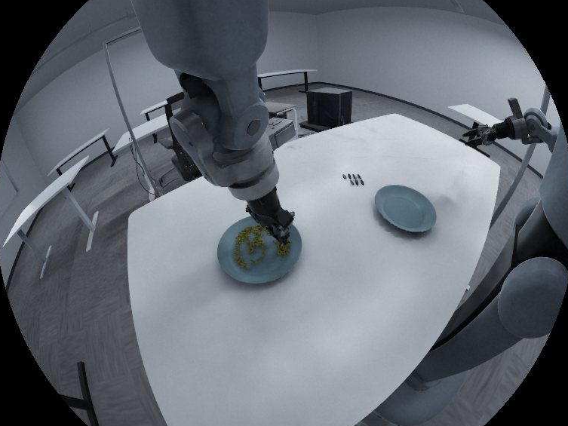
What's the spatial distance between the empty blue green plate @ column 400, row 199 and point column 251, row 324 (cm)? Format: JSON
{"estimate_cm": 49.5}
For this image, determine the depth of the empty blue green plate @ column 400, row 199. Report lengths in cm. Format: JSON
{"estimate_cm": 50.3}
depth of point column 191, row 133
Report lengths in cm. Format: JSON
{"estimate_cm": 15.6}
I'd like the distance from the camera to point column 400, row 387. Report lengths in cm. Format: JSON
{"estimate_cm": 45.2}
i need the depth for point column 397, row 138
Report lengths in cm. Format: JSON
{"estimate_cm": 81.8}
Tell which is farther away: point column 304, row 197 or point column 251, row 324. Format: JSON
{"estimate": "point column 304, row 197"}
